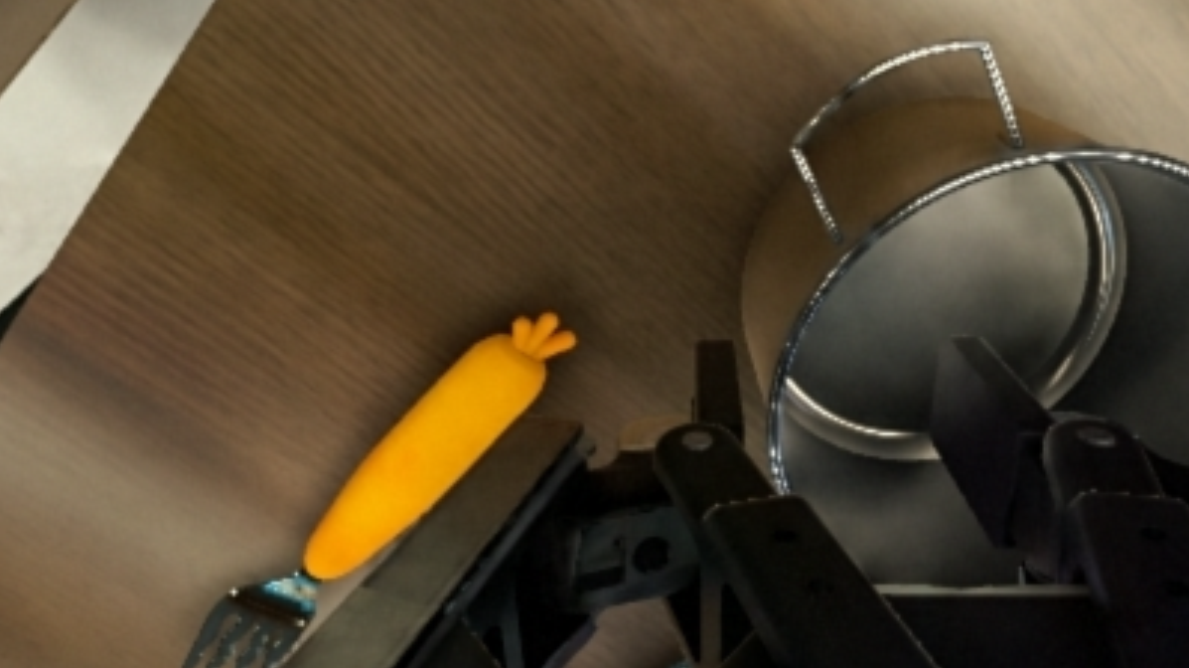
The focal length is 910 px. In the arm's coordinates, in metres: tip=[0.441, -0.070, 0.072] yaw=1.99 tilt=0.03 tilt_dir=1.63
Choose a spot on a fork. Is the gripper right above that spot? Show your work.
Fork: pixel (445, 436)
Going straight down, the gripper lands at: (783, 281)
Offset right in the image ≈ -0.083 m
Offset up in the image ≈ -0.032 m
Image right, in the arm's axes = (cos(yaw), sin(yaw)) = (cos(1.99), sin(1.99)) = (-0.407, 0.913)
Image up, in the arm's axes = (-sin(yaw), cos(yaw)) = (-0.913, -0.407)
Move = offset right × image right + offset up × image up = -0.083 × (-0.407, 0.913) + (-0.032) × (-0.913, -0.407) = (0.063, -0.063) m
New position = tip + move = (0.441, -0.070) + (0.063, -0.063) = (0.504, -0.133) m
Length of the move = √(0.063² + (-0.063)²) = 0.089 m
Lined up (within 0.02 m)? 0.089 ≥ 0.02, so no
